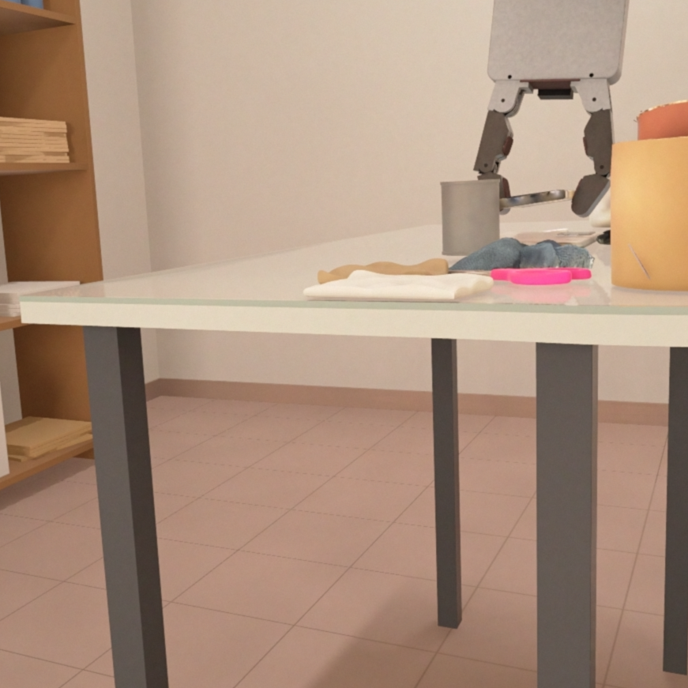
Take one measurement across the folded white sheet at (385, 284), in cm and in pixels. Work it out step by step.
Real size ≈ 12.5 cm
Opposite edges: (325, 283), (492, 287)
Apparent size = √((492 - 325)² + (287 - 283)²) = 167 px
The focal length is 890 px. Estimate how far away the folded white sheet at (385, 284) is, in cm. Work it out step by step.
Distance = focal length · real size / apparent size = 890 · 12.5 / 167 = 66.6 cm
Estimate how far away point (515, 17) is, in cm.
109.2
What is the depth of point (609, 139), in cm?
105.0
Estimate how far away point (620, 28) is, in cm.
104.0
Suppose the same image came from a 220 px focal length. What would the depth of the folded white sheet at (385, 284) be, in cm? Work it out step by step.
Distance = focal length · real size / apparent size = 220 · 12.5 / 167 = 16.5 cm
